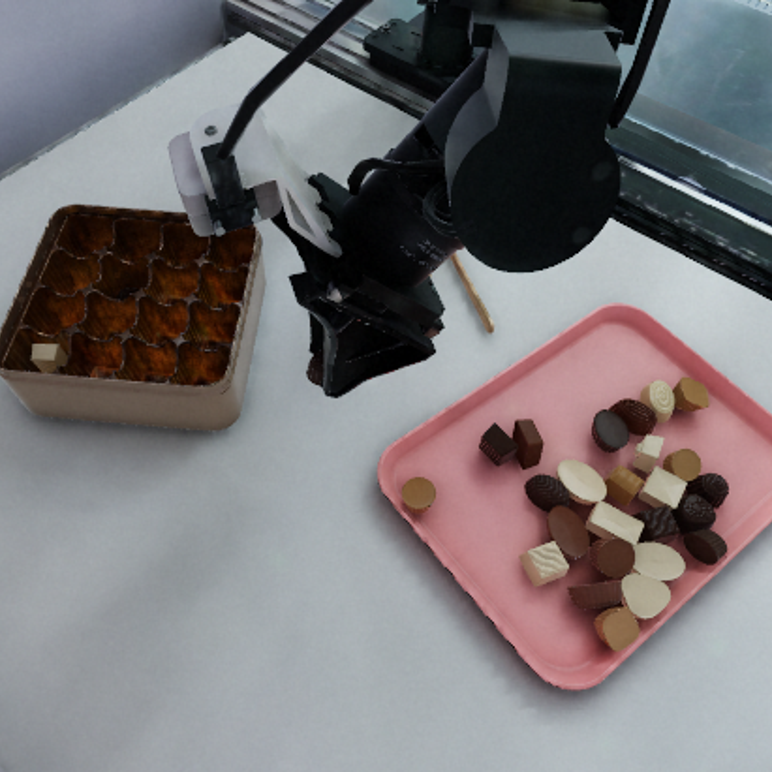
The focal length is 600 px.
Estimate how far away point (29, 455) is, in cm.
48.3
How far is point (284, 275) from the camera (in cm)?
58.2
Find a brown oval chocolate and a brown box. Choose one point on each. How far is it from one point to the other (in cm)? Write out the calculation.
Brown oval chocolate: pixel (566, 530), depth ≈ 44.9 cm
Brown box: pixel (57, 387), depth ≈ 45.6 cm
Gap in the image plane ≈ 39.8 cm
Depth gap = 45.6 - 44.9 = 0.7 cm
Straight-line distance = √(gap in the image plane² + depth gap²) = √(39.8² + 0.7²) = 39.8 cm
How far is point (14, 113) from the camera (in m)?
0.677
